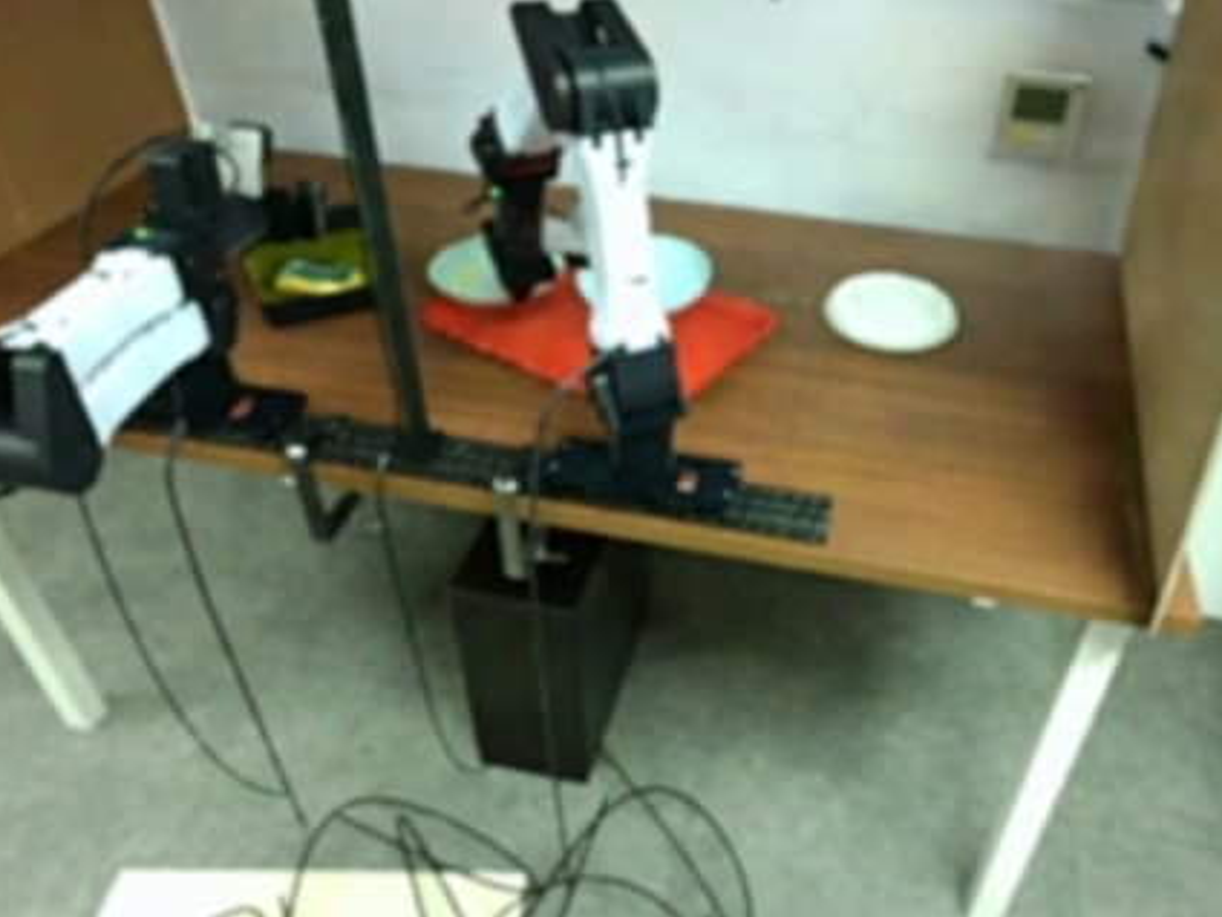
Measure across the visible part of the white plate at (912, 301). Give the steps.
Real span ≈ 17.6 cm
Opposite edges: (824, 311), (953, 311)
Span in pixels = 953 − 824 = 129 px
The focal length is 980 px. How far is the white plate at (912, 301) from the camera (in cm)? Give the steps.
Depth = focal length × real span / span in pixels = 980 × 17.6 / 129 = 133.7 cm
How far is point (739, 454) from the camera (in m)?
1.118
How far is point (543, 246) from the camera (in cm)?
119.9
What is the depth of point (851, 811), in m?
1.601
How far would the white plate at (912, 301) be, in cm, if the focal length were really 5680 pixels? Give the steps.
Depth = focal length × real span / span in pixels = 5680 × 17.6 / 129 = 774.9 cm
